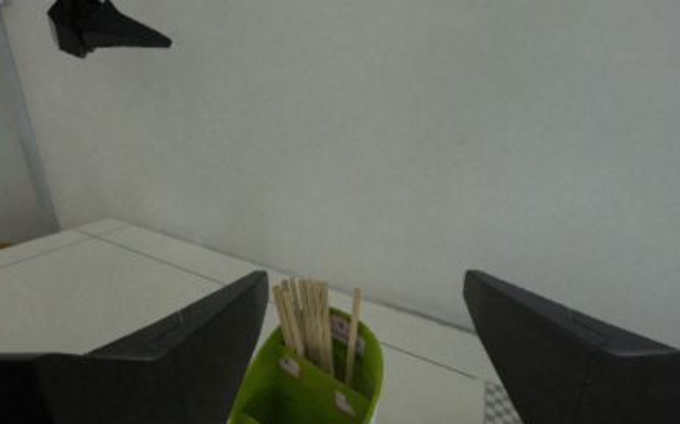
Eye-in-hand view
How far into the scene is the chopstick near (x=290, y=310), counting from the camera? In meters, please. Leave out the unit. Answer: 0.275
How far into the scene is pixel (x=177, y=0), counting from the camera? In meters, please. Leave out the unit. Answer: 0.583
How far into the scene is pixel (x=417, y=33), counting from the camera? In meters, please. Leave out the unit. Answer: 0.430
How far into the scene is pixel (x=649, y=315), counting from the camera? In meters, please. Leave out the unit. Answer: 0.411
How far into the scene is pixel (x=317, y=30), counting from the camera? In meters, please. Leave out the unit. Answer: 0.489
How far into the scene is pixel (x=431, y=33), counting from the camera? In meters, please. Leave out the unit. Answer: 0.423
